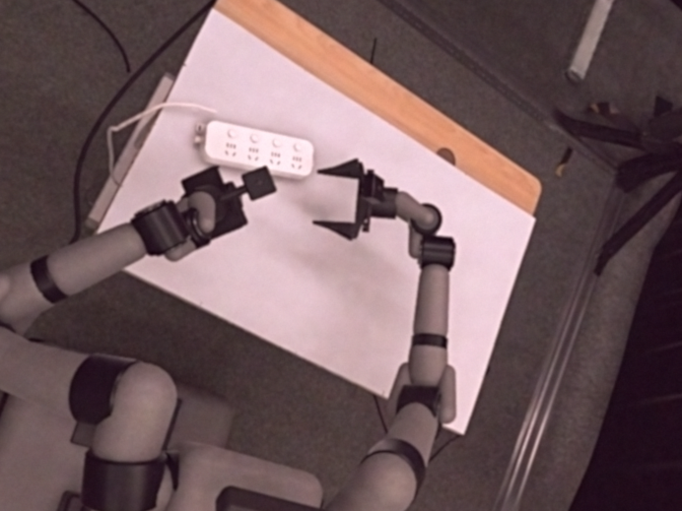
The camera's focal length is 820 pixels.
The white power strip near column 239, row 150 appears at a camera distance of 5 feet.
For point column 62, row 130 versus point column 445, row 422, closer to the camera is point column 445, row 422.
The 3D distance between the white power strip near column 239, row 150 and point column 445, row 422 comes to 2 feet.
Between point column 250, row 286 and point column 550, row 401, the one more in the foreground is point column 250, row 286.
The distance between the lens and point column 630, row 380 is 9 feet.
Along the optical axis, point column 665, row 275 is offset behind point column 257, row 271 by 4 feet.
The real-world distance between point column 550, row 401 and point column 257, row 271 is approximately 4 feet.
